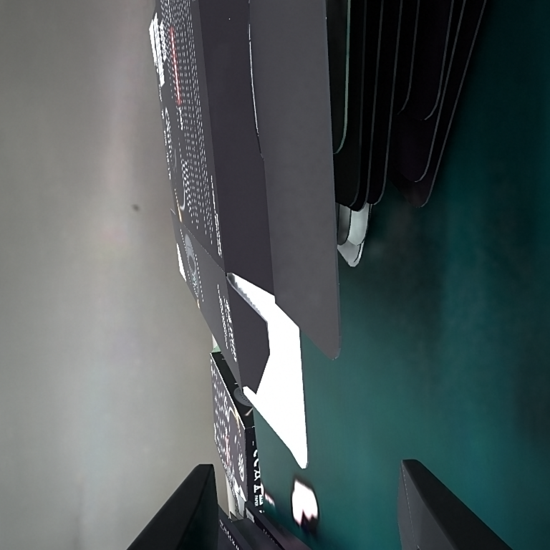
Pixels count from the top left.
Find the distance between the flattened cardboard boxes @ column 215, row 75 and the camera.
14.6 cm
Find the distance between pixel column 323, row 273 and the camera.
9.4 cm
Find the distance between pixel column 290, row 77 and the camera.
9.8 cm
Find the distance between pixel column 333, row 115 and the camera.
10.5 cm
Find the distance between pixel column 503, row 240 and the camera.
10.8 cm
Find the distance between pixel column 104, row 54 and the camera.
84.0 cm
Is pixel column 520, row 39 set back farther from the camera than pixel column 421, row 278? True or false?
False
